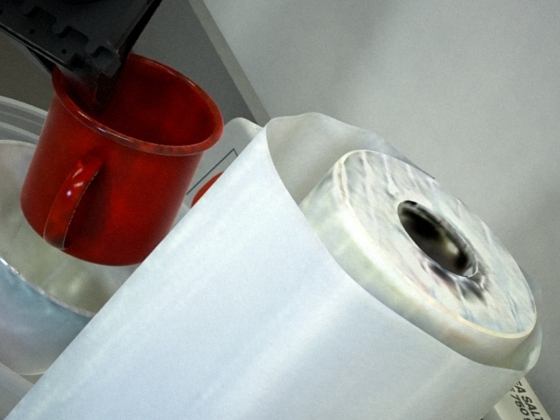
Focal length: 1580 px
The actual distance between the point at (495,311) and the point at (236,316) is close to 11 cm.
Depth-wise, the point at (485,80) exceeds the point at (90,75) by 22 cm.
Seen from the camera, the point at (292,165) lies at a depth of 68 cm.
